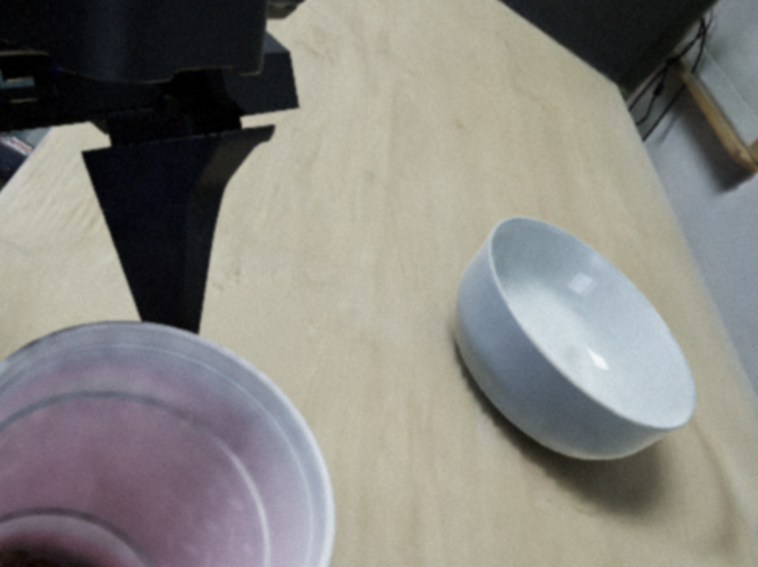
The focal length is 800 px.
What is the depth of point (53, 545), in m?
0.265
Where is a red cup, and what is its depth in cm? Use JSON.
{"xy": [201, 531], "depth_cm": 25.1}
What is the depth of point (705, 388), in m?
0.729
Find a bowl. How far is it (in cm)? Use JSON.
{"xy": [604, 373], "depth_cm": 60.4}
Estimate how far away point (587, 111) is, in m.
1.141
